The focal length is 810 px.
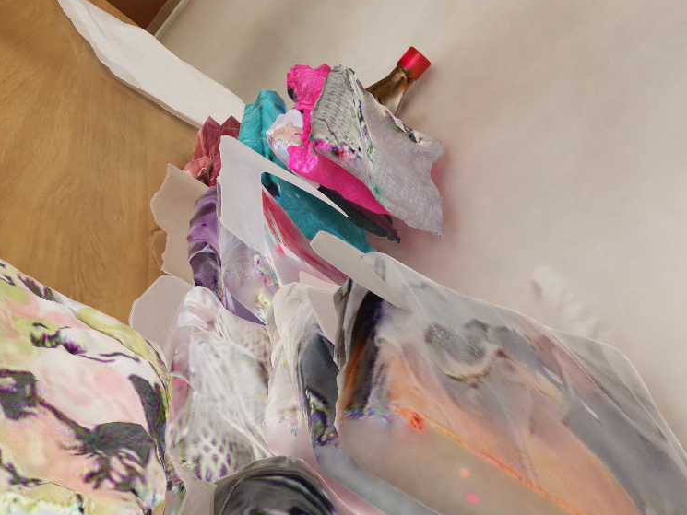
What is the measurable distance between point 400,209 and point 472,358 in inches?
13.95

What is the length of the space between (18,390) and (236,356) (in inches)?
5.64

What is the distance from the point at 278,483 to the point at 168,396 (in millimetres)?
64

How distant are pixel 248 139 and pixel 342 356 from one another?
415mm

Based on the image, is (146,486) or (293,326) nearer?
(146,486)

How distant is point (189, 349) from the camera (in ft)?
1.25

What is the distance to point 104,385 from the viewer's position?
11.14 inches

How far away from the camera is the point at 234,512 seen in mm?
267

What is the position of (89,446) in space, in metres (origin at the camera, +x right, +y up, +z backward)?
(-0.080, -0.060, -0.256)

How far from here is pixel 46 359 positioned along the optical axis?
0.908 ft

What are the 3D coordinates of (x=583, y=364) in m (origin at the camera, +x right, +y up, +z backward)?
(0.101, -0.045, -0.343)

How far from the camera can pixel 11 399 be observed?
0.25 m

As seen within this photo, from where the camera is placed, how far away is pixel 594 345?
369 mm

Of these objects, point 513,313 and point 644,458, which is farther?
point 513,313

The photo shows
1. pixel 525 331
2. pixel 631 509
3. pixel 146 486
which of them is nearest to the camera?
pixel 146 486

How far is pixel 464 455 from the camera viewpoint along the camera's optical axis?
24.8 cm

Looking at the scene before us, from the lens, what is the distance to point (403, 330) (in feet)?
0.91
